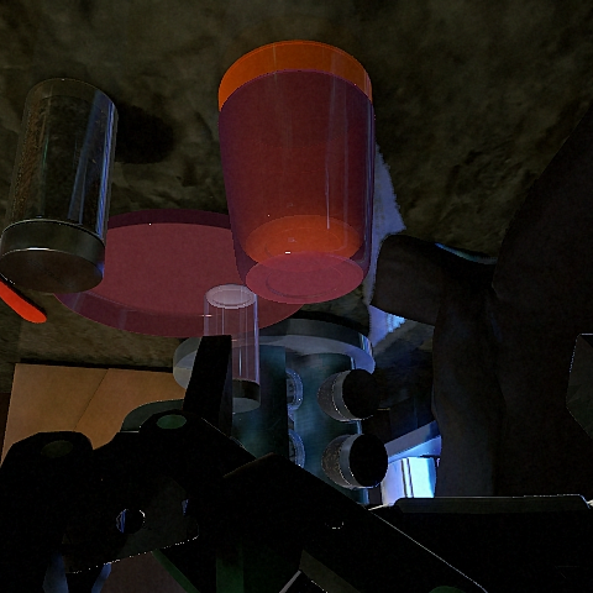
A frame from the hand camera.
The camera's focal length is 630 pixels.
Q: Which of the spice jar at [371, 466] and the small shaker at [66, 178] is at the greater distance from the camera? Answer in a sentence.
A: The spice jar is further away.
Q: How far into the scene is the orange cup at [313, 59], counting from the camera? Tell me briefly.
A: Roughly 11.0 inches.
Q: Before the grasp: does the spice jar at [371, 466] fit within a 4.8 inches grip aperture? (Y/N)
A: Y
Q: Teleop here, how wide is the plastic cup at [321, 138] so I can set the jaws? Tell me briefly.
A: roughly 2.6 inches
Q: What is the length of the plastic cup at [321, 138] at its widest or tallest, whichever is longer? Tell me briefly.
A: Around 4.0 inches long.
